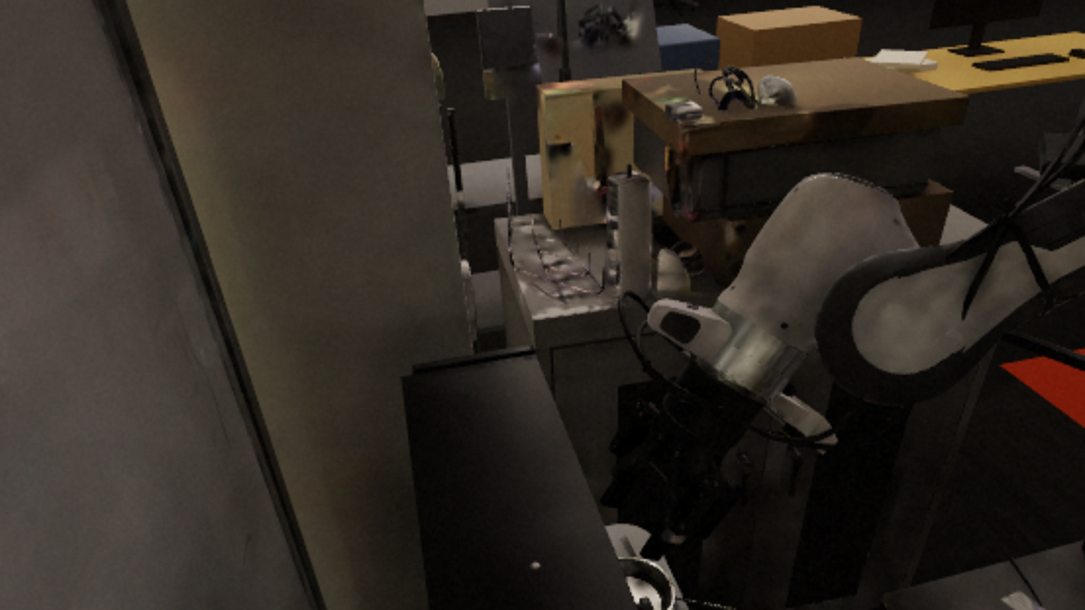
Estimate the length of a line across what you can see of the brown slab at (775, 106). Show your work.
Real span ≈ 49.3 cm
Endpoints: (639, 119), (949, 90)
Span in the image = √((949 − 639)² + (119 − 90)²) = 311 px
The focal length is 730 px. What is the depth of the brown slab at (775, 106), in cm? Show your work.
Distance = focal length × real span / span in the image = 730 × 49.3 / 311 = 115.7 cm
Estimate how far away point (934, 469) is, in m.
1.617
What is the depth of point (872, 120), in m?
1.130
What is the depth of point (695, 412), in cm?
60.6
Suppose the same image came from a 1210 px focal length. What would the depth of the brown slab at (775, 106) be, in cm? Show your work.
Distance = focal length × real span / span in the image = 1210 × 49.3 / 311 = 191.8 cm
